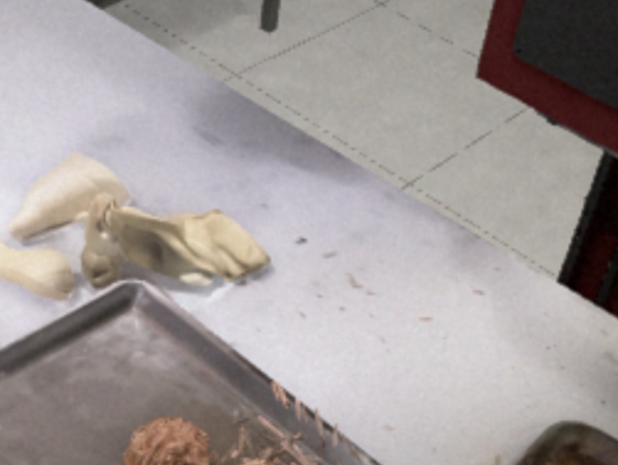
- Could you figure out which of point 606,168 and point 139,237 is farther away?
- Point 606,168
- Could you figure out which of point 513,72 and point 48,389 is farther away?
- Point 513,72
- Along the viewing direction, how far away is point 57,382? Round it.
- About 102 cm
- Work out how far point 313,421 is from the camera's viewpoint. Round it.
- About 100 cm
